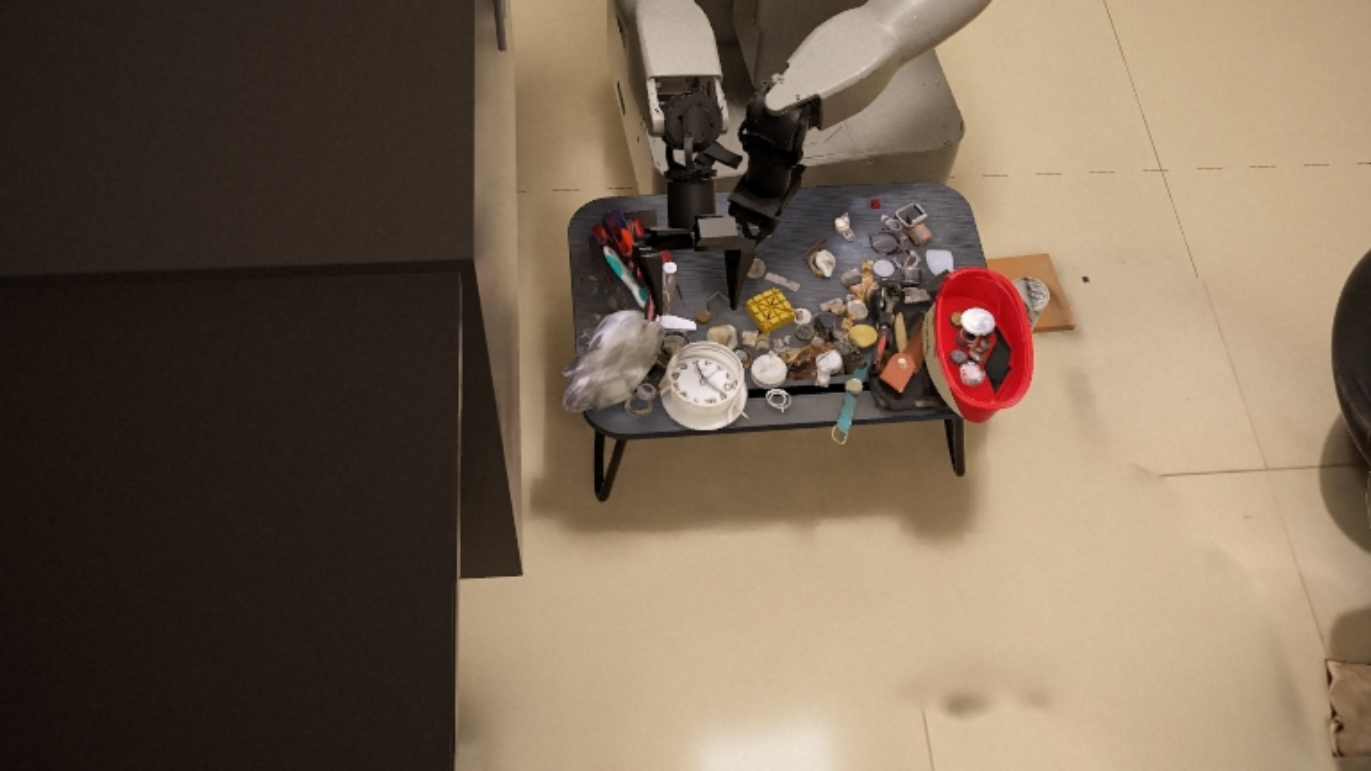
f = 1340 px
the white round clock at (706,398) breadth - 0.12 m
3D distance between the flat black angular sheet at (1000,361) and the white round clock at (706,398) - 0.41 m
